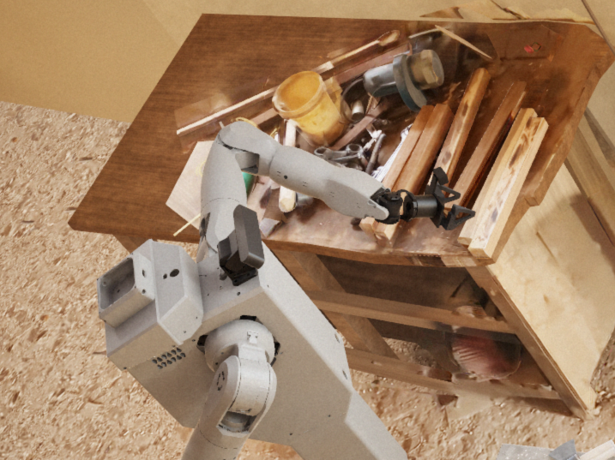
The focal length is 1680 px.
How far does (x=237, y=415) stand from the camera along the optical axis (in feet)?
12.11

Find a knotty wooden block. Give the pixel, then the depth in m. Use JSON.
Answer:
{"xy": [453, 150], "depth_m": 4.595}

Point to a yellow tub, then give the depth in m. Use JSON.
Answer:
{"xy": [311, 104], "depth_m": 4.835}

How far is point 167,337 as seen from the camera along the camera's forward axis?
3.64 meters

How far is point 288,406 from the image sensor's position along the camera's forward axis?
3907 mm

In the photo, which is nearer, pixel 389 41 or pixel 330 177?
pixel 330 177

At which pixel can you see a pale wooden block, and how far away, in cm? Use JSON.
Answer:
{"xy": [505, 156], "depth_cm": 445.8}

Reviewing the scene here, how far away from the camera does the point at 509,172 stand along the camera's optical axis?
440.9cm

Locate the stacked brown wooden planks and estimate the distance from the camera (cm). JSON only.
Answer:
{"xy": [389, 181], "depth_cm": 460.7}

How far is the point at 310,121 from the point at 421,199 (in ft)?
2.61

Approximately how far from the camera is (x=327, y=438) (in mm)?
4001

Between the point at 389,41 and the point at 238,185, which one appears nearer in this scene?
the point at 238,185

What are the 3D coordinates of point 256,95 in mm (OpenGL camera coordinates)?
(-160, 425, -5294)

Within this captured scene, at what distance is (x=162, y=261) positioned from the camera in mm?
3740

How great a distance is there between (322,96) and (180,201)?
621 millimetres

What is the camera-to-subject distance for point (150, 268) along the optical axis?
12.223 ft

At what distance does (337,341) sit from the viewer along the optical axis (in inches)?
156.77

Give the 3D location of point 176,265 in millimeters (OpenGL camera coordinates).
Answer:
(-291, -78, -3718)

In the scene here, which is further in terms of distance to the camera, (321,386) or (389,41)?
(389,41)

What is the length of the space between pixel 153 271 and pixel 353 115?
54.46 inches

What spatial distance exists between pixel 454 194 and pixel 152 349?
1.00 m
